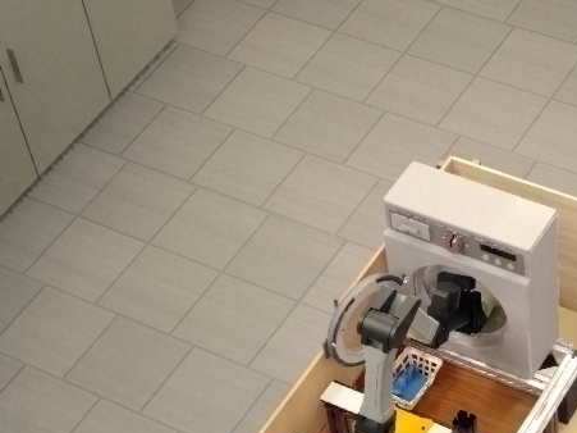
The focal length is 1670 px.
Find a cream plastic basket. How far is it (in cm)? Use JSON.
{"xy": [402, 356], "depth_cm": 404.7}
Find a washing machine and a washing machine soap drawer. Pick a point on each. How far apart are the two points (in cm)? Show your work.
Washing machine: at (512, 254), depth ≈ 369.8 cm
Washing machine soap drawer: at (412, 226), depth ≈ 380.8 cm
Offset in the image plane ≈ 23.1 cm
Depth offset = 380.8 - 369.8 = 11.0 cm
Distance = √(offset in the image plane² + depth offset²) = √(23.1² + 11.0²) = 25.6 cm
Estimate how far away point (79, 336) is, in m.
5.42
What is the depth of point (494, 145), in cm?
584.4
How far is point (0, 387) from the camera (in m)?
5.30
